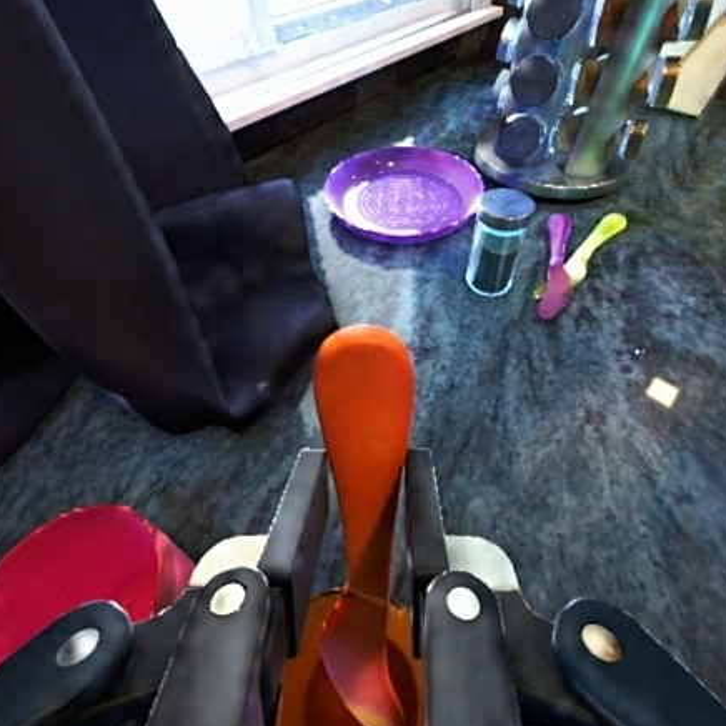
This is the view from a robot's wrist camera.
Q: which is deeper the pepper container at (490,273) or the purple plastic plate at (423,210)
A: The purple plastic plate.
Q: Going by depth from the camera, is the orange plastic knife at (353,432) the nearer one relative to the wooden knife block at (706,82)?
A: Yep.
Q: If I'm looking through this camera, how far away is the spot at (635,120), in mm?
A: About 356 millimetres.
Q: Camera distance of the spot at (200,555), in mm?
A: About 267 millimetres.
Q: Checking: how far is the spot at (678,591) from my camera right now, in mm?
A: About 231 millimetres.
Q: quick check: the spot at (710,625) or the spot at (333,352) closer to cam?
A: The spot at (333,352).
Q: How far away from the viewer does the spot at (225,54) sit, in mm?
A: About 441 millimetres.
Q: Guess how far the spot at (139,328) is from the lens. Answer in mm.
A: About 248 millimetres.
